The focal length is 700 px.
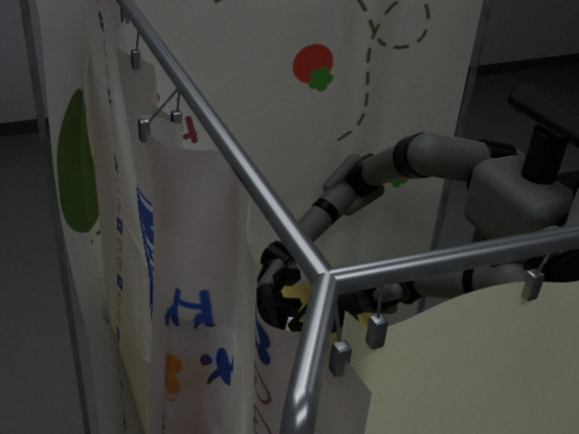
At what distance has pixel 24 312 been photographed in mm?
2735

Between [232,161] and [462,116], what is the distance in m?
1.374

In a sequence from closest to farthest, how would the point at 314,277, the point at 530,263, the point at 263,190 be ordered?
the point at 314,277, the point at 263,190, the point at 530,263

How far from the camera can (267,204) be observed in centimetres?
46.7

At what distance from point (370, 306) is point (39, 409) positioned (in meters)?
1.560

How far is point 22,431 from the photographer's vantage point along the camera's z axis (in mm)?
2244

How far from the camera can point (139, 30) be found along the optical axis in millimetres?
761

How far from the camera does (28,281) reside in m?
2.896

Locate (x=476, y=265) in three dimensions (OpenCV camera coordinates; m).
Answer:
(0.115, 0.030, 0.436)

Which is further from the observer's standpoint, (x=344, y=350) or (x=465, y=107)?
(x=465, y=107)

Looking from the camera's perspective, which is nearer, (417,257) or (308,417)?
(308,417)

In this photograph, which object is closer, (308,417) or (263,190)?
(308,417)

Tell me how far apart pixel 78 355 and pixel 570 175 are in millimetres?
1229

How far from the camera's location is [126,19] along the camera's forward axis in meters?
0.948

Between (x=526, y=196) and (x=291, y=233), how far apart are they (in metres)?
0.869

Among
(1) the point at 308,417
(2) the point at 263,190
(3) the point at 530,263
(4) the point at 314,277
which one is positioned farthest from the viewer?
(3) the point at 530,263

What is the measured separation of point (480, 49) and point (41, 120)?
101.5 centimetres

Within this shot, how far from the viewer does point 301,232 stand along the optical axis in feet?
1.435

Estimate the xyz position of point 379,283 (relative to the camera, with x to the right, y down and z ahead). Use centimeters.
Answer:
(5.3, 4.0, 41.4)

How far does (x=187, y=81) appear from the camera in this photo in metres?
0.634

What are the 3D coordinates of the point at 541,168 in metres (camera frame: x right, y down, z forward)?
(0.430, -0.081, 1.222)

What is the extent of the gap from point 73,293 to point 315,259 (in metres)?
2.618

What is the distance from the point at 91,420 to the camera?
90.61 inches
